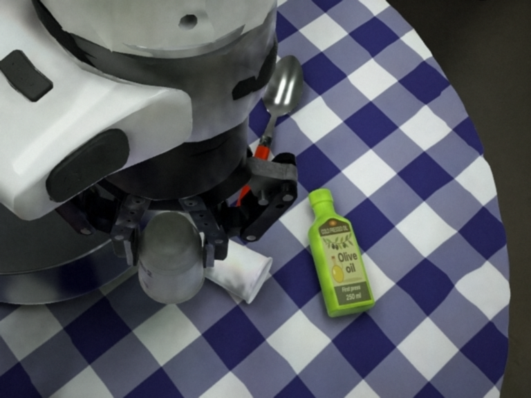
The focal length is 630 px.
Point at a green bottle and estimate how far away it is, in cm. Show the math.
Pixel: (338, 265)
Endpoints: (319, 189), (352, 313)
Span in pixels = √((352 − 319)² + (313 − 189)²) = 128 px
Real span ≈ 12.2 cm
Depth = focal length × real span ÷ span in pixels = 630 × 12.2 ÷ 128 = 60.0 cm
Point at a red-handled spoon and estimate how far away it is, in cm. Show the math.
Pixel: (289, 79)
Endpoints: (262, 101), (288, 112)
Span in pixels = √((288 − 262)² + (112 − 101)²) = 28 px
Real span ≈ 3.1 cm
Depth = focal length × real span ÷ span in pixels = 630 × 3.1 ÷ 28 = 69.8 cm
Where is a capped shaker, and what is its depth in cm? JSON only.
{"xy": [161, 258], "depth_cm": 36.9}
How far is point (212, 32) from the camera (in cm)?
19.1
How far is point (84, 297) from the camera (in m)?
0.562
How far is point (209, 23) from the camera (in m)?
0.189
